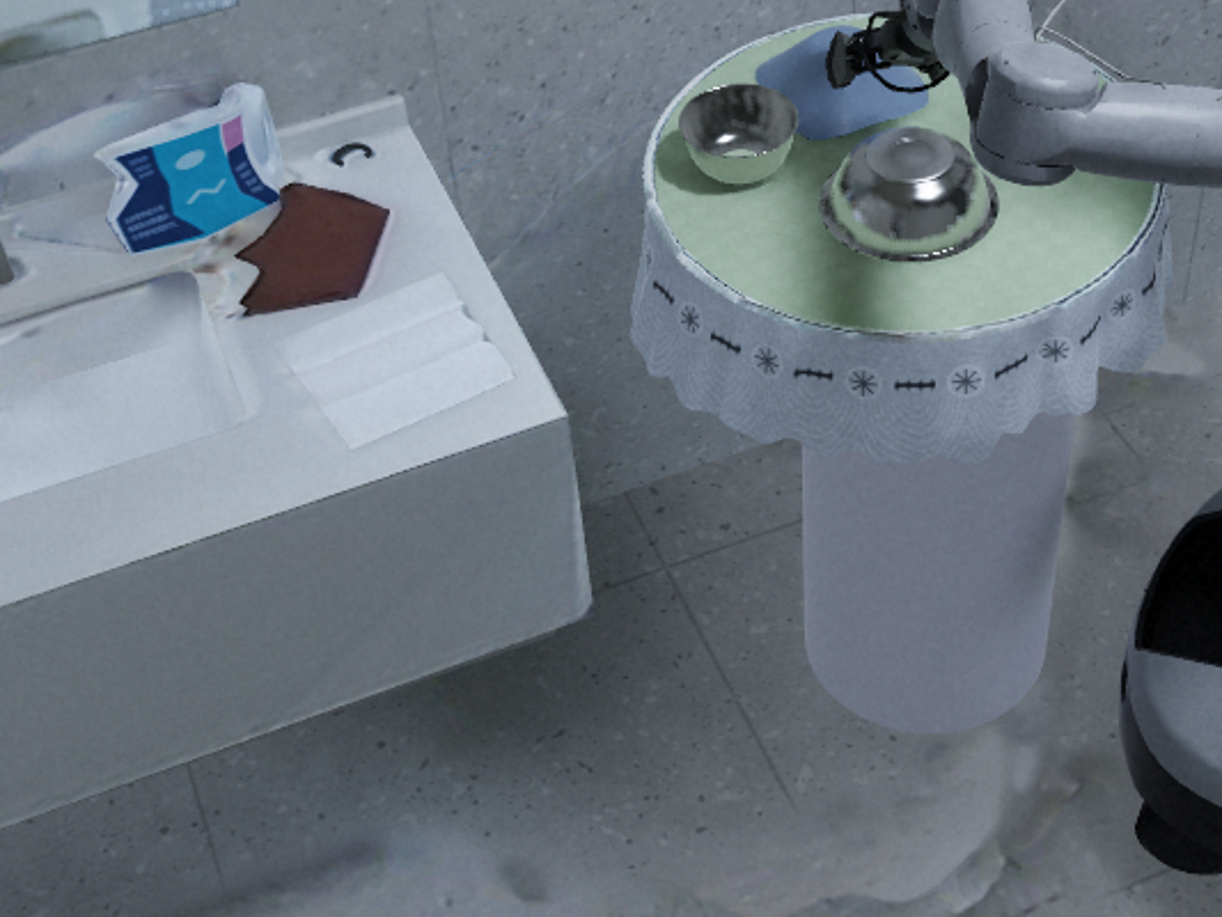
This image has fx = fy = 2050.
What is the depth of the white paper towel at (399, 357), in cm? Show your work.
Real size ≈ 21.5 cm
Edges: (314, 396), (478, 323)
Size in pixels = sqrt((478 - 314)^2 + (396 - 323)^2) = 180 px
Distance from the camera = focal length * real size / size in pixels = 2050 * 21.5 / 180 = 244.9 cm
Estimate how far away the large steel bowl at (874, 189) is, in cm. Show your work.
Real size ≈ 17.5 cm
Edges: (858, 252), (964, 146)
Size in pixels = sqrt((964 - 858)^2 + (252 - 146)^2) = 150 px
Distance from the camera = focal length * real size / size in pixels = 2050 * 17.5 / 150 = 239.2 cm
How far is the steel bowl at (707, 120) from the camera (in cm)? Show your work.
Real size ≈ 13.6 cm
Edges: (680, 132), (793, 132)
Size in pixels = 793 - 680 = 113 px
Distance from the camera = focal length * real size / size in pixels = 2050 * 13.6 / 113 = 246.7 cm
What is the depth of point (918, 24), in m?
2.226
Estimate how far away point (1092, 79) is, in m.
1.882
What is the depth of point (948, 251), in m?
2.362
